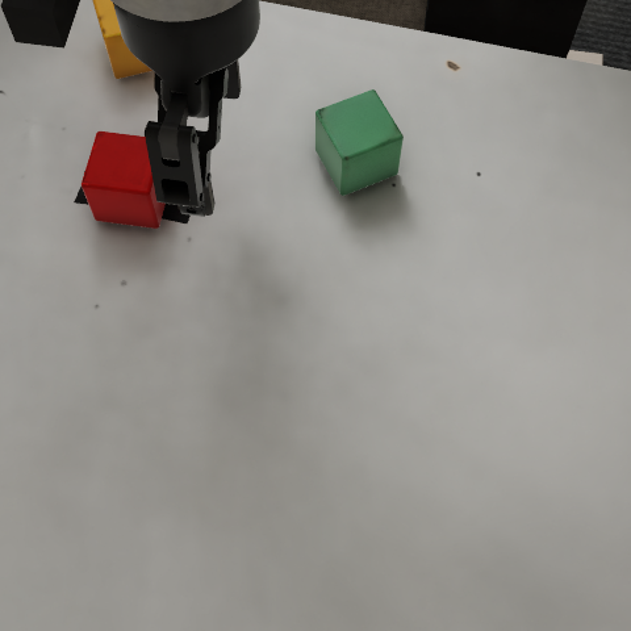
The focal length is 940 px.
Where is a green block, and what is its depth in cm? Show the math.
Position in the image: (373, 143)
Edges: (342, 100), (375, 182)
Apparent size = √((375 - 342)² + (182 - 100)²) = 88 px
Actual size ≈ 6.4 cm
Depth = focal length × actual size / apparent size = 940 × 6.4 / 88 = 68.4 cm
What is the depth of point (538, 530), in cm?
58.4
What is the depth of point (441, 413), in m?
0.62
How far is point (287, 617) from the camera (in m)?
0.56
